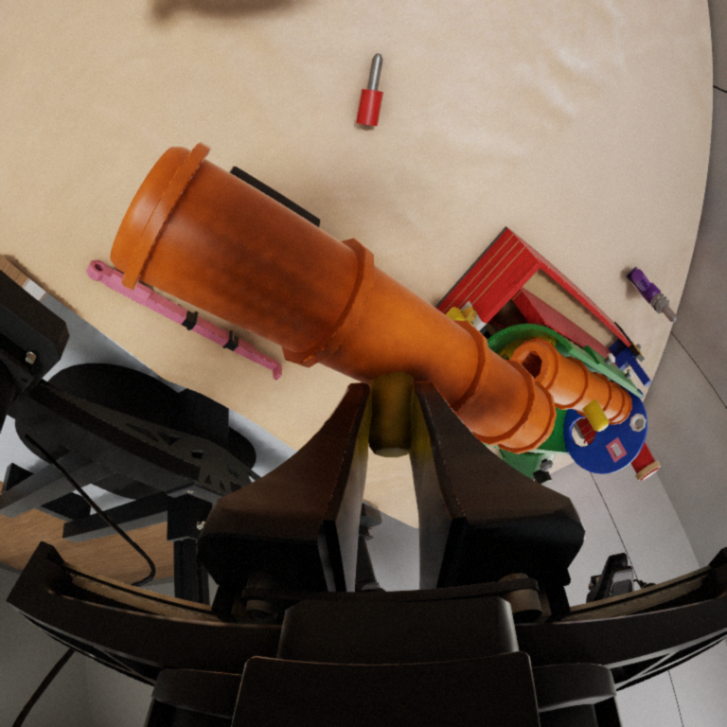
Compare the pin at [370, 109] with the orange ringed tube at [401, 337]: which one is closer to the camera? the orange ringed tube
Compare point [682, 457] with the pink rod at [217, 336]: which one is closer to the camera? the pink rod at [217, 336]
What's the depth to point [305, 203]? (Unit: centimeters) 22.9 cm
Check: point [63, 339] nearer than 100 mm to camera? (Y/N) N
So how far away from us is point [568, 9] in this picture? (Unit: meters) 0.141 m
